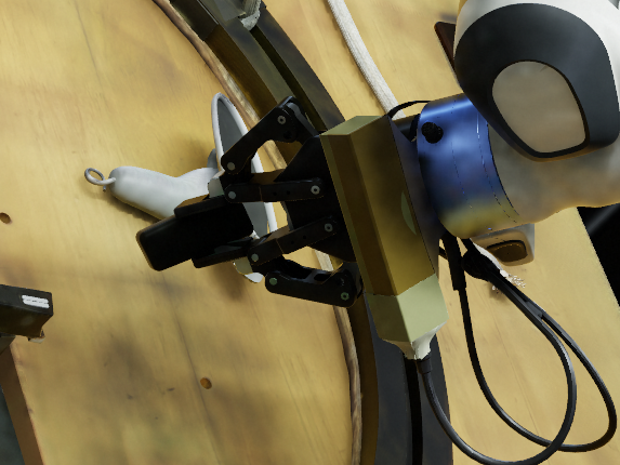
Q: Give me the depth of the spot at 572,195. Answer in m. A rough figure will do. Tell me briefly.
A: Somewhere near 1.5 m.
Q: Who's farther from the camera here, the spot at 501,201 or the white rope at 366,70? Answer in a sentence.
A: That would be the white rope at 366,70.
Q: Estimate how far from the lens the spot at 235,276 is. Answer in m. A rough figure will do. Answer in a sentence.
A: The depth is 1.8 m.
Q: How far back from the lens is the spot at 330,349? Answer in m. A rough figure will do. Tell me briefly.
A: 1.9 m or so.
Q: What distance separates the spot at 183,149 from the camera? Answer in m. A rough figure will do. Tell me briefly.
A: 1.9 m.
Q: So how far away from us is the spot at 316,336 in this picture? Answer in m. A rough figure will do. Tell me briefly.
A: Approximately 1.9 m.
